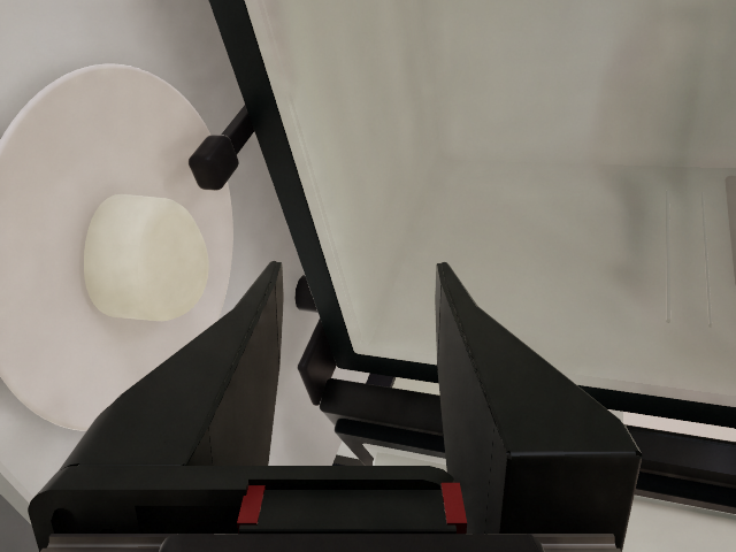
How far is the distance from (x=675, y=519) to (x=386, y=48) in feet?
1.167

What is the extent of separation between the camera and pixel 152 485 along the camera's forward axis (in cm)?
9.0

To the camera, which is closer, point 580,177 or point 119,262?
point 119,262

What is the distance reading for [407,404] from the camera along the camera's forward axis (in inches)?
16.67

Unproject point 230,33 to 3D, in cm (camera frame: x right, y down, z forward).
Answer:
(-6.3, -11.1, 29.1)

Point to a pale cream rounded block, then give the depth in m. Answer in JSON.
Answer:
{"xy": [169, 276], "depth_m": 0.274}

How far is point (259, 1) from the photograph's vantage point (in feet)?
0.907

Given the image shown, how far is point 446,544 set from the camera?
0.263 feet

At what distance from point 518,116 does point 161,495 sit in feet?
1.585

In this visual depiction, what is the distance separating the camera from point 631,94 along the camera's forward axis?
0.477 meters

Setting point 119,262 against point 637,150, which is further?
point 637,150

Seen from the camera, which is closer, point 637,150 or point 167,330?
point 167,330

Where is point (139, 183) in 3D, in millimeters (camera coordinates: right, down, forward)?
(-106, -43, 294)

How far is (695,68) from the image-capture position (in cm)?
45.0

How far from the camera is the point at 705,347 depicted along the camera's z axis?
1.278ft

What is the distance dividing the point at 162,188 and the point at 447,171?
306mm

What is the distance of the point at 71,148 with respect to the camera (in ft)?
0.824

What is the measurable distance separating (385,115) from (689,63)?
0.220 m
